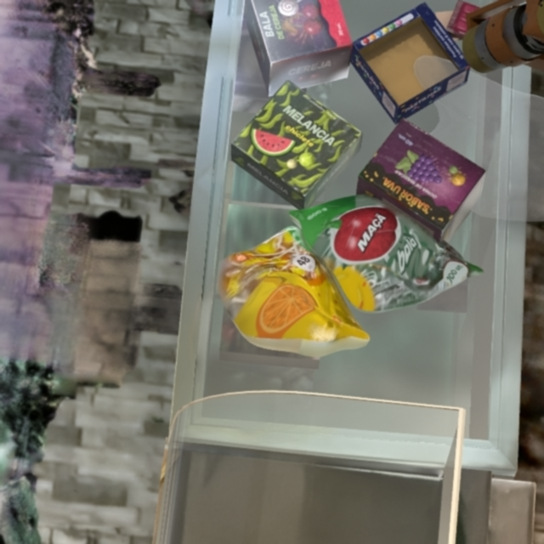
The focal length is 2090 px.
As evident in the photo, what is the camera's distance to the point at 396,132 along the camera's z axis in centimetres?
282.8

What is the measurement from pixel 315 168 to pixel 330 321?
24.7 centimetres

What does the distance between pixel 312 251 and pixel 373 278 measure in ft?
0.32

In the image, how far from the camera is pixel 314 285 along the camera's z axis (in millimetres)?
2779

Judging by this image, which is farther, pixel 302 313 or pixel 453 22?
pixel 453 22

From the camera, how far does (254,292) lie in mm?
2761

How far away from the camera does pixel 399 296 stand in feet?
9.11

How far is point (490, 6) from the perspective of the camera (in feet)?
8.36

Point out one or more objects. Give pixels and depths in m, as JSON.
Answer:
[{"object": "purple box", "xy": [396, 170], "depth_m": 2.807}, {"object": "empty blue cardboard box", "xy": [403, 92], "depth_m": 2.954}, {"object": "yellow candy bag", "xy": [263, 300], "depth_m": 2.746}]

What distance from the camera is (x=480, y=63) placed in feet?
8.39

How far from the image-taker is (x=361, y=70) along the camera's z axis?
2941 millimetres

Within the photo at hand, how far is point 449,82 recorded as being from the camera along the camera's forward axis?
9.567 feet

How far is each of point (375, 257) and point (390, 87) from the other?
29.9 centimetres

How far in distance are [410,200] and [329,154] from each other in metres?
0.14

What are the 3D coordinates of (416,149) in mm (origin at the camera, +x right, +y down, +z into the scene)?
(196, -166, 2820)

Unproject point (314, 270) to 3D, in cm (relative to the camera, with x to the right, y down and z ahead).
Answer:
(5.6, -0.2, 279.0)

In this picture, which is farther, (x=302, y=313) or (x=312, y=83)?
(x=312, y=83)
